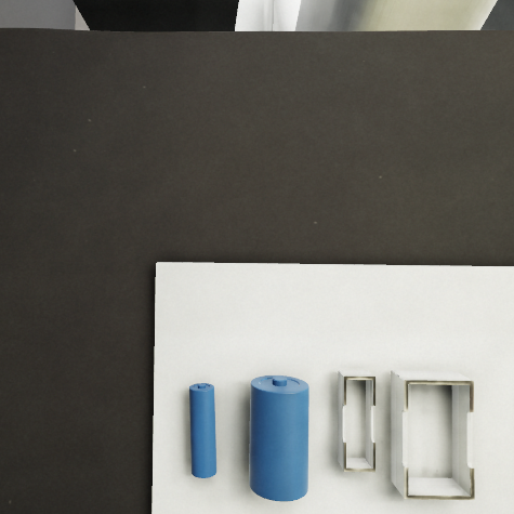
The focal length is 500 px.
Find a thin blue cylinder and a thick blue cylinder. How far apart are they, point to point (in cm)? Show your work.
Thin blue cylinder: at (206, 453), depth ≈ 28.4 cm
Thick blue cylinder: at (268, 400), depth ≈ 26.8 cm
Offset in the image plane ≈ 4.9 cm
Depth offset = 28.4 - 26.8 = 1.6 cm
Straight-line distance = √(offset in the image plane² + depth offset²) = √(4.9² + 1.6²) = 5.2 cm
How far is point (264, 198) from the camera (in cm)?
30.9
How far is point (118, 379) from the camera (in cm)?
30.6
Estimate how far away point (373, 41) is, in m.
0.312
